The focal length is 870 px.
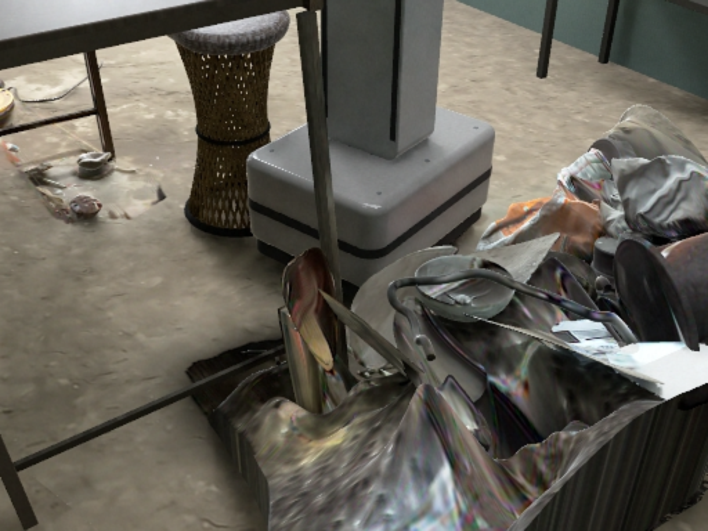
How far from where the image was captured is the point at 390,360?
1.43m

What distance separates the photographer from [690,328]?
4.679 ft

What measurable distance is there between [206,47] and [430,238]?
668mm

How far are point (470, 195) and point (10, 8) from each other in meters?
1.25

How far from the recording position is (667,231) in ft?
5.62

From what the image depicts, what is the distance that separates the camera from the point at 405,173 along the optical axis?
1.94 m

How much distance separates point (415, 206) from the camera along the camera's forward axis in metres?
1.93

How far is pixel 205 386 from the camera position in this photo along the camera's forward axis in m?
1.52

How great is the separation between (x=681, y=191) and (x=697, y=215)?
56mm

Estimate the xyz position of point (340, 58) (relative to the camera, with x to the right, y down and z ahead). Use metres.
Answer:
(-0.029, -0.458, 1.926)

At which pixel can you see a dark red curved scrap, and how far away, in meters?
[293,288], 1.445 meters

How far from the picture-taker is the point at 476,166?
2.10 meters

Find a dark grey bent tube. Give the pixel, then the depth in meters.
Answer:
[445,280], 1.424 meters

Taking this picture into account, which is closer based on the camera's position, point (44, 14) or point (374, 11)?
point (44, 14)

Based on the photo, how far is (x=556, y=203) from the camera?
6.132 ft

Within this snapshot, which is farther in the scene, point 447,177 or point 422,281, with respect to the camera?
point 447,177

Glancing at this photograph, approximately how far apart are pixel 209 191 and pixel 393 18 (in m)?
0.69

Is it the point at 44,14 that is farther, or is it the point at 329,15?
the point at 329,15

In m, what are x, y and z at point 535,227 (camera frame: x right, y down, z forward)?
(0.392, -0.082, 1.876)
